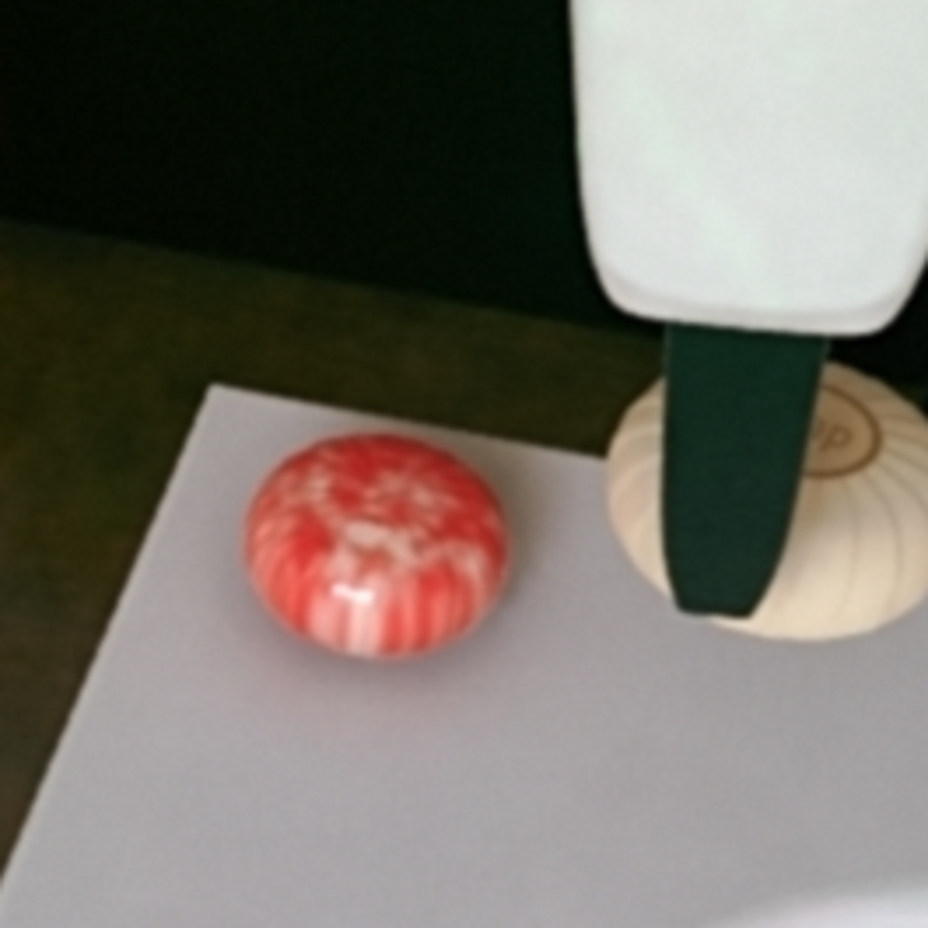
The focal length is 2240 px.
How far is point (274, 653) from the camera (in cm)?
43.5
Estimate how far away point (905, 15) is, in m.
0.229
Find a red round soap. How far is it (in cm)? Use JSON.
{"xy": [407, 583], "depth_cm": 42.0}
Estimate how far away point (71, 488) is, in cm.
179.7
